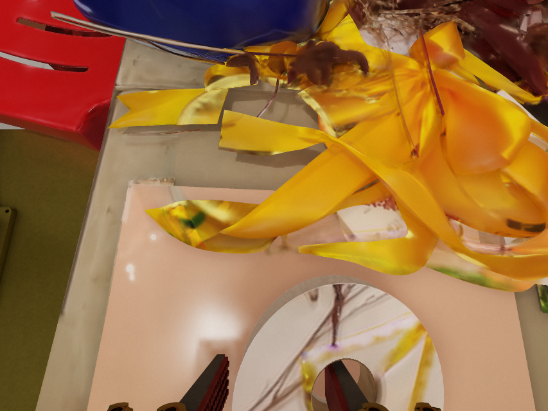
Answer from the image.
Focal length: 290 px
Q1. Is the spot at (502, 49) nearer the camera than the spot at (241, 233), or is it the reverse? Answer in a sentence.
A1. For the spot at (502, 49) versus the spot at (241, 233), closer to the camera is the spot at (241, 233).

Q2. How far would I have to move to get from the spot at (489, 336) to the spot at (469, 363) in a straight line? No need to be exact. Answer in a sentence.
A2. The straight-line distance between the spot at (489, 336) and the spot at (469, 363) is 2 cm.

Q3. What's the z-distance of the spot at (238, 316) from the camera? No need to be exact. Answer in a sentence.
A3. Relative to the camera, the spot at (238, 316) sits at a depth of 19 cm.

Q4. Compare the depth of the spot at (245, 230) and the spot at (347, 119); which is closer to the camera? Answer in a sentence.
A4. Out of the spot at (245, 230) and the spot at (347, 119), closest to the camera is the spot at (245, 230).

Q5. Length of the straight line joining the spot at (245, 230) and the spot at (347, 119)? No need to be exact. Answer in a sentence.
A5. The vector from the spot at (245, 230) to the spot at (347, 119) has a length of 11 cm.

